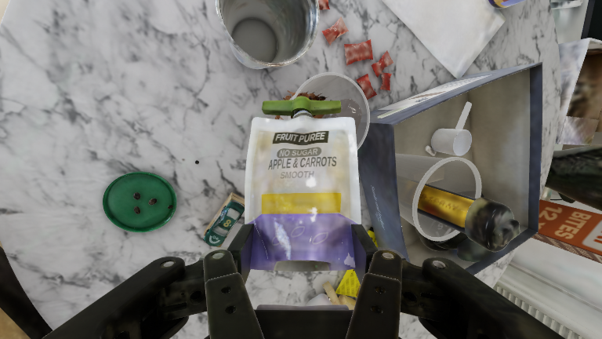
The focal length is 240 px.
**Question:** Tell me the distance from the viewpoint to the wrapped sweet at (x=364, y=79). Use millimeters.
**Answer:** around 390 millimeters

**Question:** Tell me the distance from the viewpoint to the green lid at (x=143, y=181). Use millimeters.
**Answer:** around 325 millimeters

**Question:** Tell me the distance from the viewpoint to point (x=165, y=49). Use millimeters.
**Answer:** around 302 millimeters

